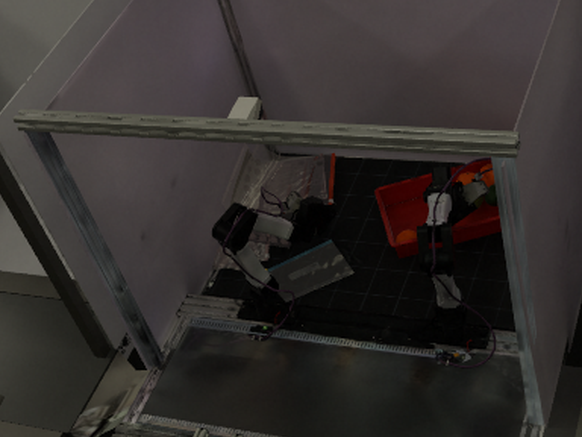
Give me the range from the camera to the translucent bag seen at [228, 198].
3.66 m
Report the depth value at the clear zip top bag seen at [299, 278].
3.40 m
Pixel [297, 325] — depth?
3.25 m
